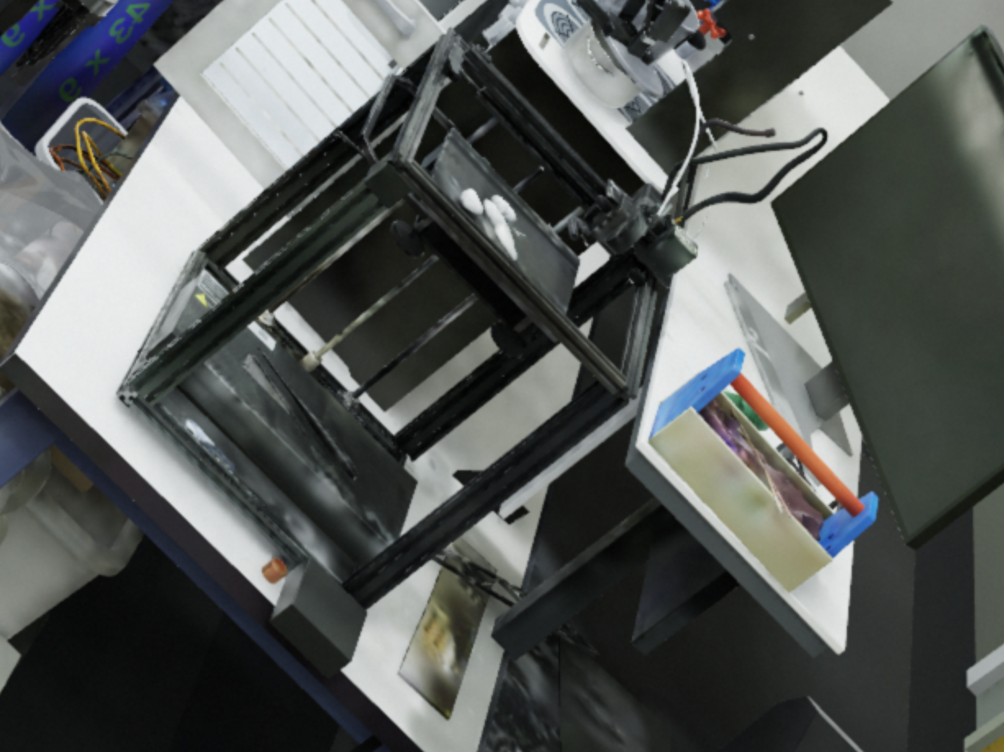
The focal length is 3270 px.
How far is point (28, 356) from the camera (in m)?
3.768
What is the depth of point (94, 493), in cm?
440.3
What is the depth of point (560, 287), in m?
3.916
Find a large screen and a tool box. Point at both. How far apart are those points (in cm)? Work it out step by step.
Large screen: at (944, 343), depth ≈ 401.7 cm
Tool box: at (695, 430), depth ≈ 368.6 cm
Gap across the image ≈ 33.8 cm
Depth gap = 401.7 − 368.6 = 33.1 cm
Distance = √(gap across the image² + depth gap²) = √(33.8² + 33.1²) = 47.3 cm
